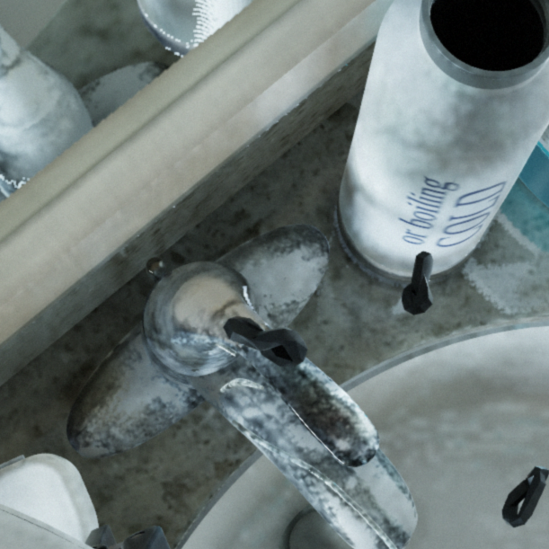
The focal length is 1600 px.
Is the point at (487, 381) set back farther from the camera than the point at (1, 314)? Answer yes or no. Yes
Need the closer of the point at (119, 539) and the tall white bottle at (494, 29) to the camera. tall white bottle at (494, 29)
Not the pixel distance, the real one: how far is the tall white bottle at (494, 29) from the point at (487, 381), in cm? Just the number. 29.2
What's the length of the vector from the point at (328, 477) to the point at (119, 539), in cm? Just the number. 12.4
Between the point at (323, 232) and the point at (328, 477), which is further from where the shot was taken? point at (323, 232)
